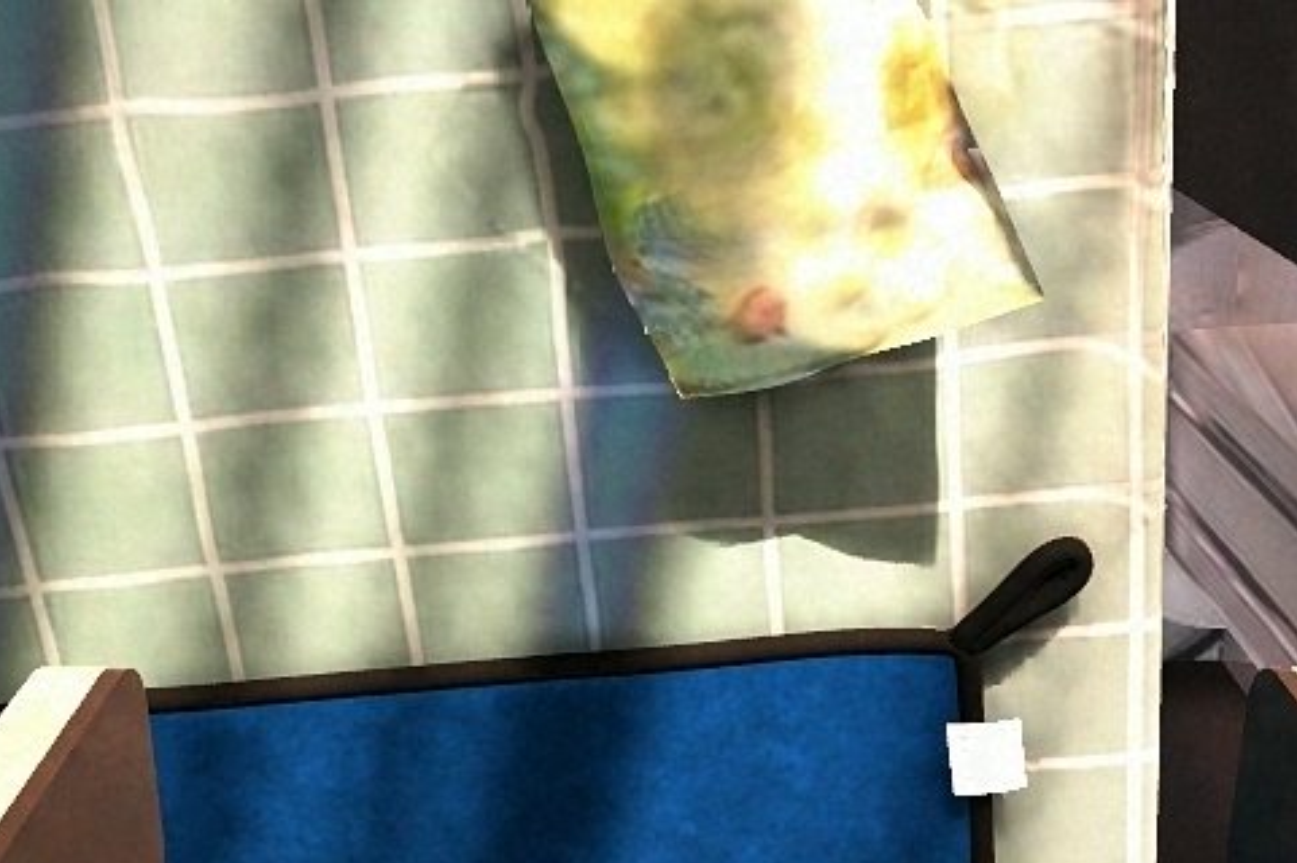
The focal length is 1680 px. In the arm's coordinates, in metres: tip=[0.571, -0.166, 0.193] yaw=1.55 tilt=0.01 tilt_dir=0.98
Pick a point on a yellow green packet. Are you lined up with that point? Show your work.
Yellow green packet: at (732, 254)
Where the gripper would land: (659, 180)
Error right in the image: about 0.016 m
Error up in the image: about -0.017 m
Image right, in the arm's axes = (cos(yaw), sin(yaw)) = (cos(1.55), sin(1.55)) = (0.021, 1.000)
Image up, in the arm's axes = (-sin(yaw), cos(yaw)) = (-1.000, 0.021)
Move = error right * image right + error up * image up = 0.016 * (0.021, 1.000) + (-0.017) * (-1.000, 0.021) = (0.017, 0.016) m
Target = tip + move = (0.571, -0.166) + (0.017, 0.016) = (0.588, -0.150) m
Distance to move = sqrt(0.017^2 + 0.016^2) = 0.023 m
Lined up (within 0.02 m)? 0.023 >= 0.02, so no
